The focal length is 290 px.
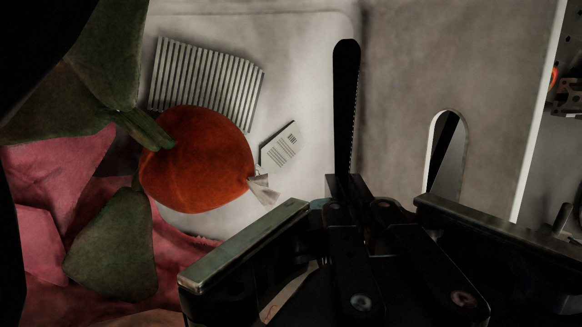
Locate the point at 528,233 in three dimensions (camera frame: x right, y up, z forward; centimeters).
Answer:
(8.0, -2.4, 9.8)

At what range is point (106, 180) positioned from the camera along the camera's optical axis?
0.729ft

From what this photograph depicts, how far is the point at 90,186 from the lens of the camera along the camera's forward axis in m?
0.219

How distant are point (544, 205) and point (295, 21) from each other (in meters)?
0.403

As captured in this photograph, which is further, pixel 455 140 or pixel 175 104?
pixel 455 140

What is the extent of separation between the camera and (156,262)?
0.238m

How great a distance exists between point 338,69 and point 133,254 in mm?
182

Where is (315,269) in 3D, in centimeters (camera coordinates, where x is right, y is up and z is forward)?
(2.7, -11.9, 32.7)

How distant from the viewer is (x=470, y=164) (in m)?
0.170

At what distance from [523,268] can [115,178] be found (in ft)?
0.817

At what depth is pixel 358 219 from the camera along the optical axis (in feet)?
0.475

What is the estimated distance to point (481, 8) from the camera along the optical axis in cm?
15.1

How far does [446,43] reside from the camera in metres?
0.175

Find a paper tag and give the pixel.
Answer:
(269, 151)

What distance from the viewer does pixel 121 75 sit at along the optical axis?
0.165 m

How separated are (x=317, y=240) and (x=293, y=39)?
7.31 inches

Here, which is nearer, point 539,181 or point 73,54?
point 73,54

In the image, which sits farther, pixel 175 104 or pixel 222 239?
pixel 222 239
